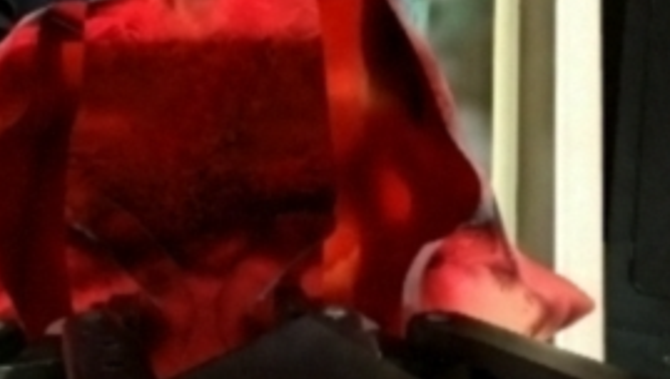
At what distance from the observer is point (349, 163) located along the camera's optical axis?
10.72 inches

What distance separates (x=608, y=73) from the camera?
0.642m

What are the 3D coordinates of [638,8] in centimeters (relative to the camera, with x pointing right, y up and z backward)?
(24.7, 15.6, -63.1)

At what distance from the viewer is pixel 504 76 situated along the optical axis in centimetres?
35.0

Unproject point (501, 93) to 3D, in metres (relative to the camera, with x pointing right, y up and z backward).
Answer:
(0.076, 0.048, -0.348)

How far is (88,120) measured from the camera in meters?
0.152

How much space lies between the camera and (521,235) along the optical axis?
33.5 cm

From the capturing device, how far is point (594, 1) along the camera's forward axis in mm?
317

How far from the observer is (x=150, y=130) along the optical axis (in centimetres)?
15.5

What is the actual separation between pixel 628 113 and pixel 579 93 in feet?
1.101

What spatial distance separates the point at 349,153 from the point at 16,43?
0.142 meters

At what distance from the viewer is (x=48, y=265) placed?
250 millimetres

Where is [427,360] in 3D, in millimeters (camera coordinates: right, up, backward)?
(15, -31, -131)

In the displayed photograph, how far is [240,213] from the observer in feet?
0.501
